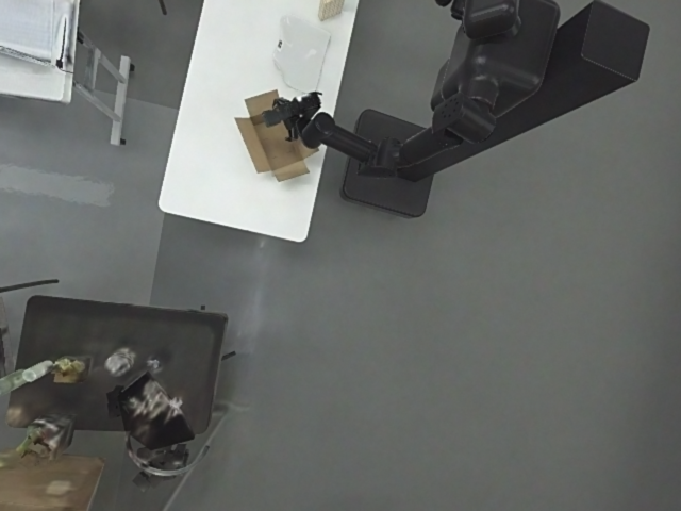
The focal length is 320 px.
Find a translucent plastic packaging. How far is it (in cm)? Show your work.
Position in the image: (296, 32)
Edges: (289, 86), (307, 21)
Size in the image = sqrt((307 - 289)^2 + (86 - 21)^2) = 67 px
True size ≈ 28.3 cm
Depth = focal length * true size / size in the image = 320 * 28.3 / 67 = 135.2 cm
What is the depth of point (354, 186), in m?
1.948
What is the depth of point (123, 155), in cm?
189.4
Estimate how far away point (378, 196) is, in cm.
198.0
